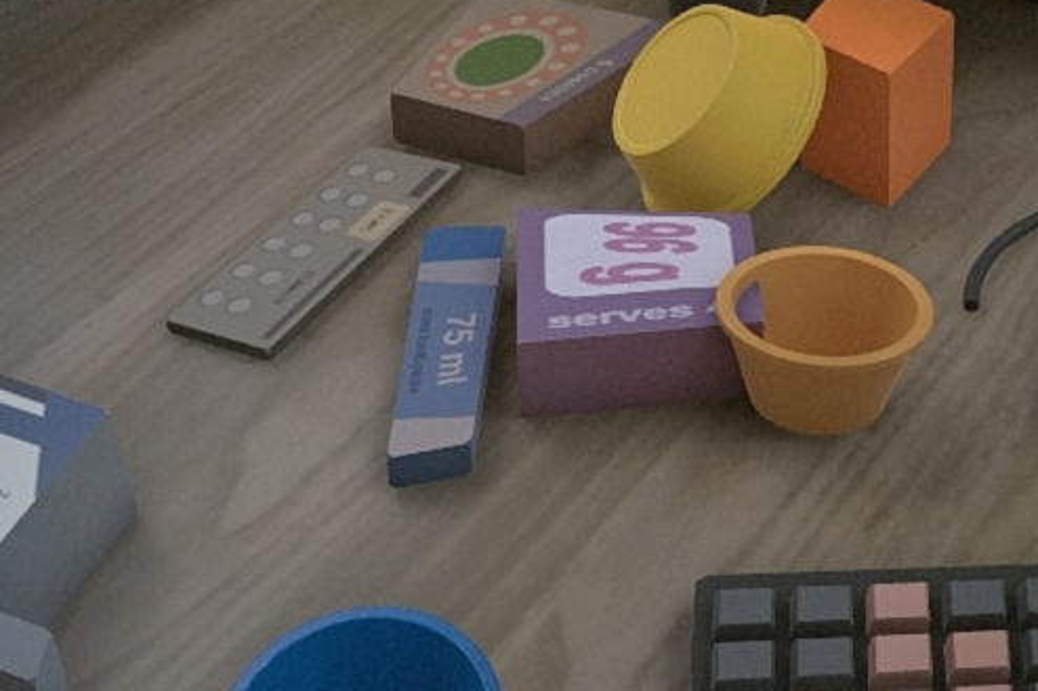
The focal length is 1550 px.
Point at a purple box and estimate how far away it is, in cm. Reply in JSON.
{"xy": [631, 282], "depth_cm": 51.7}
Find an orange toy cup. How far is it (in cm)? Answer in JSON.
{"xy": [839, 295], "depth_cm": 52.9}
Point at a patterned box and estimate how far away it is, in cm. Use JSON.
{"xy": [547, 78], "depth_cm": 62.6}
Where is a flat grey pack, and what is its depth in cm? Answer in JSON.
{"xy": [312, 257], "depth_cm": 56.7}
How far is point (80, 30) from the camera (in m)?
0.689
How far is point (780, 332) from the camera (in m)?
0.533
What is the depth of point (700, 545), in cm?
47.9
